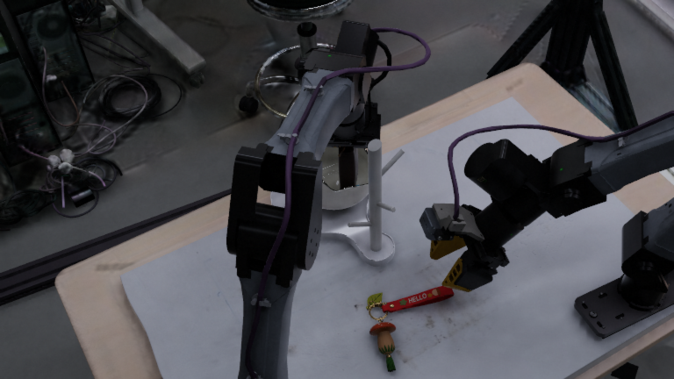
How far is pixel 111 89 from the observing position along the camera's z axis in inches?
98.21

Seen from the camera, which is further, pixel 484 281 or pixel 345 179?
pixel 345 179

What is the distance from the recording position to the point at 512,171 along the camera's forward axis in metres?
1.063

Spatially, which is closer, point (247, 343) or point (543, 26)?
point (247, 343)

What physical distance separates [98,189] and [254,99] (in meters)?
0.522

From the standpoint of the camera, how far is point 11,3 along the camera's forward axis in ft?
7.500

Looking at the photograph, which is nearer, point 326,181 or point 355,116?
point 355,116

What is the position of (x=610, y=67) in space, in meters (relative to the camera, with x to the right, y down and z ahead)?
(0.754, -0.338, 2.235)

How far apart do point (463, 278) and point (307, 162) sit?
15.27 inches

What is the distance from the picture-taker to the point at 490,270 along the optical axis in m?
1.149

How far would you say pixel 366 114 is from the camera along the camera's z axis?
119.1 centimetres

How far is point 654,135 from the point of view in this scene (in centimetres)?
97.4

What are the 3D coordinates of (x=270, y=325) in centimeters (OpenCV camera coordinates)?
(-7.4, 15.2, 91.1)

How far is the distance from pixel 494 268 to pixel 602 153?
0.745 feet

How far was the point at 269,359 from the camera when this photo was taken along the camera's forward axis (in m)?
0.928

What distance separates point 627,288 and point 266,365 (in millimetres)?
579

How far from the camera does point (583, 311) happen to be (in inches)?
47.52

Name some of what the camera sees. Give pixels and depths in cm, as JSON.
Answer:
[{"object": "white peg stand", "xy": [379, 249], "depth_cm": 129.8}, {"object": "mushroom keychain", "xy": [383, 340], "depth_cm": 118.1}]
